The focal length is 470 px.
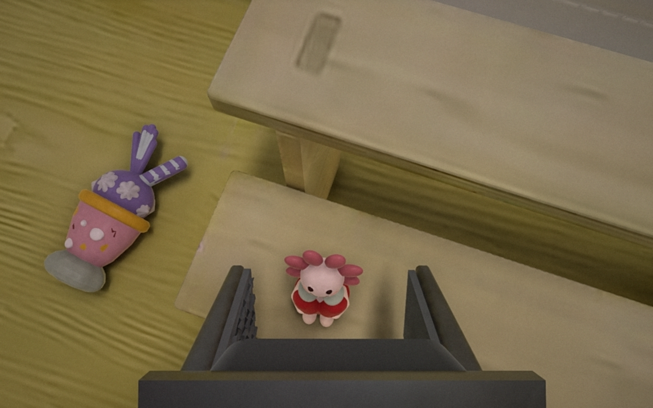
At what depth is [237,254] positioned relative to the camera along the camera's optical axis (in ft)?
0.638

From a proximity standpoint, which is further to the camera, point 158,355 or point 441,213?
point 441,213

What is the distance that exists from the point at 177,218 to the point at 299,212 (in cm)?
13.9

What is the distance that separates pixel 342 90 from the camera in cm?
15.0

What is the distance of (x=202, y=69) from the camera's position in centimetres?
34.5

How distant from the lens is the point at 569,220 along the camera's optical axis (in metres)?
0.143

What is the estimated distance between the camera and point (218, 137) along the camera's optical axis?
32.7cm

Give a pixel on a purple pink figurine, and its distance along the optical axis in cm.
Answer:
[124,196], 27.7 cm

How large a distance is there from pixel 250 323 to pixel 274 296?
0.051 meters

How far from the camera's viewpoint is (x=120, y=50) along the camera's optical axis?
1.146ft

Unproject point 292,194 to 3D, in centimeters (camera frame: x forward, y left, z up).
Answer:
(20.3, 1.5, 0.4)

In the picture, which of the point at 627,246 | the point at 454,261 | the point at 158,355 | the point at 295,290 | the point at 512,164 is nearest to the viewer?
the point at 512,164

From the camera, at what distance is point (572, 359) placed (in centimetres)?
18.3

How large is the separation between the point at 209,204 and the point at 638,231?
244 mm

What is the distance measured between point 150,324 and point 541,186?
0.789 ft

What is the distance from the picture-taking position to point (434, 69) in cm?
15.3

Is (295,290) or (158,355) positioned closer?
(295,290)

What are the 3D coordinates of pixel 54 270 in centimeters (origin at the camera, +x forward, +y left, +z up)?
(26.6, 15.5, -3.8)
